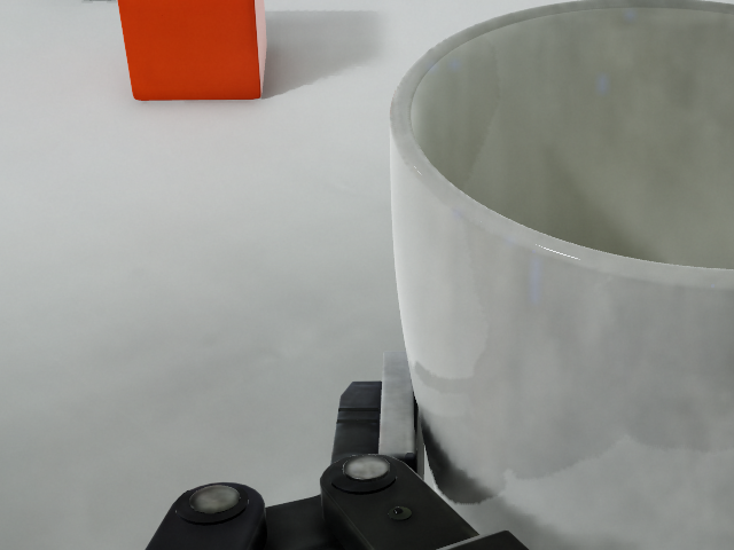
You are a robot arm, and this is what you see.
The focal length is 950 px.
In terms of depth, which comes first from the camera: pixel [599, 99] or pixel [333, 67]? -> Pixel [599, 99].
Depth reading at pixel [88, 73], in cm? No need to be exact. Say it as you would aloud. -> Thirty-eight centimetres.
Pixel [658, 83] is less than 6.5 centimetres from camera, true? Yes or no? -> No.
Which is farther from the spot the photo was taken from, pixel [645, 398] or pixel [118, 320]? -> Pixel [118, 320].
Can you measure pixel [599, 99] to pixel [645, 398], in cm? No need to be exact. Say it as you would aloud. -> Seven centimetres.
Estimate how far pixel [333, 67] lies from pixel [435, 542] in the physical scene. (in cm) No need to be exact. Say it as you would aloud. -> Thirty-one centimetres.
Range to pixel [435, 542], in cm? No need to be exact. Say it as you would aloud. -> Ten centimetres.
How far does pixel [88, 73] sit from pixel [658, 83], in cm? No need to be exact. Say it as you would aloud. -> Twenty-eight centimetres.
